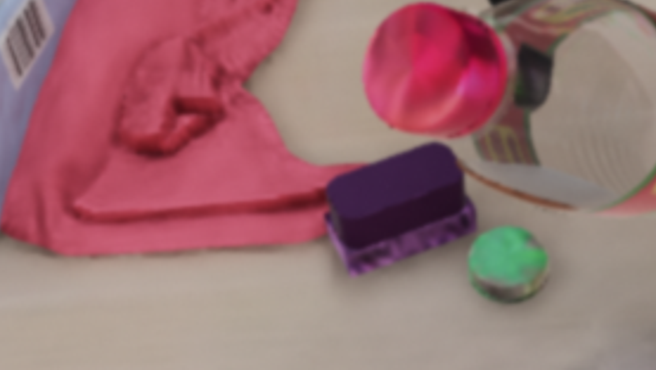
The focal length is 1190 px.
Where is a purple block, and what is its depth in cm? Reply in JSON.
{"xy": [363, 231], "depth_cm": 52.4}
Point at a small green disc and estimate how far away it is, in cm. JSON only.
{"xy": [491, 273], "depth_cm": 51.7}
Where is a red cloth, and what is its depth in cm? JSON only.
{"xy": [155, 164], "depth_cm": 59.7}
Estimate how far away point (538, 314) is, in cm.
51.0
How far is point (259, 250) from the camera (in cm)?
56.2
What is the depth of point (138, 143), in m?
0.596
